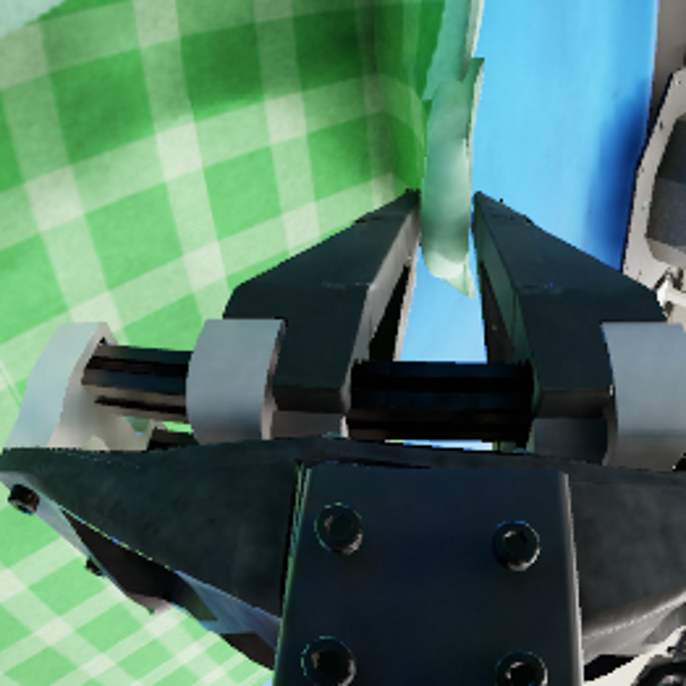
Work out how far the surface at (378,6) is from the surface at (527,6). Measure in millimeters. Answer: They're about 119 millimeters apart.
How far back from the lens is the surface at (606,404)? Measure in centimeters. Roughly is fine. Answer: Around 7 centimeters.
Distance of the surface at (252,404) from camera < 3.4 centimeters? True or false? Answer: False.
